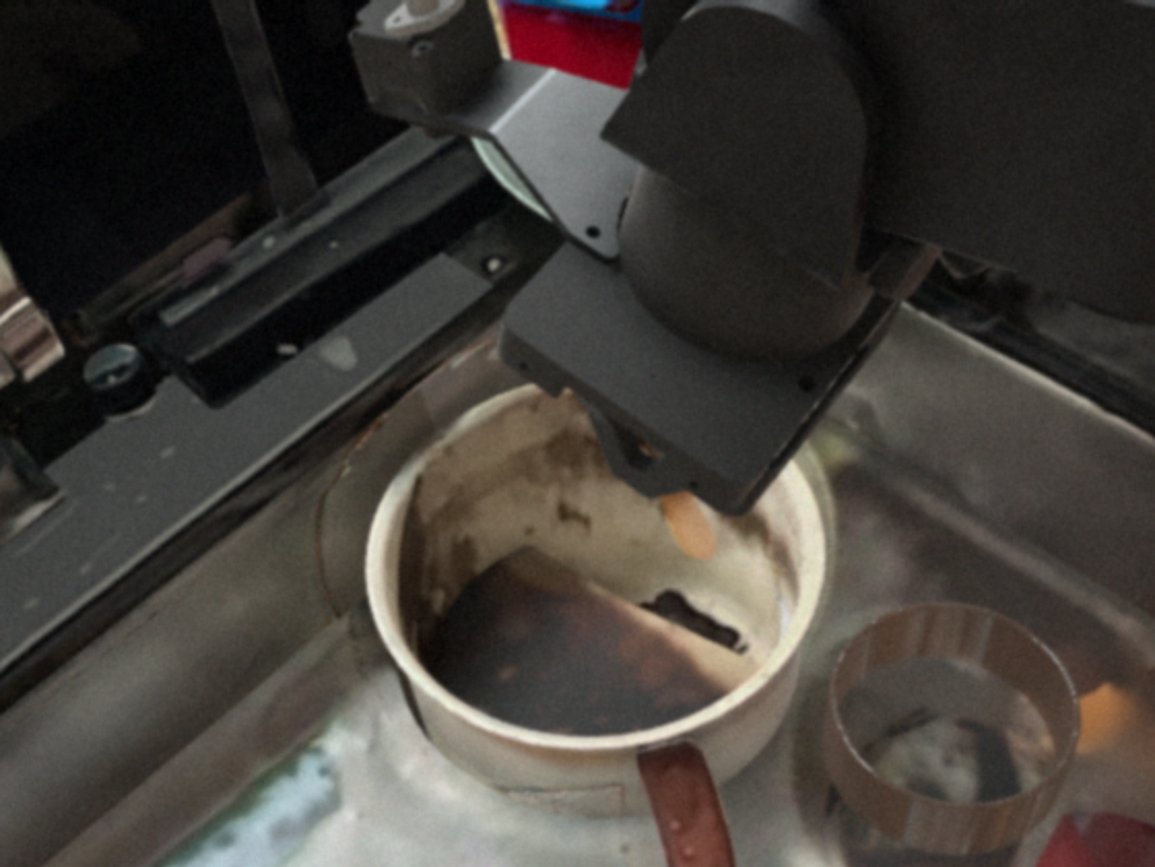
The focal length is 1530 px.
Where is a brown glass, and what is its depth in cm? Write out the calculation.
Position in the image: (861, 783)
Endpoints: (903, 843), (991, 611)
Size in pixels = √((991 - 903)² + (843 - 611)²) = 248 px
Real size ≈ 8.3 cm
Distance from the camera = focal length · real size / size in pixels = 1530 · 8.3 / 248 = 51.2 cm
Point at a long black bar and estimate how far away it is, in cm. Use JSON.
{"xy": [238, 333], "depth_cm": 53.5}
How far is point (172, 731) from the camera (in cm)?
56.5
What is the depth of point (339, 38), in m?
0.596
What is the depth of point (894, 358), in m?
0.565
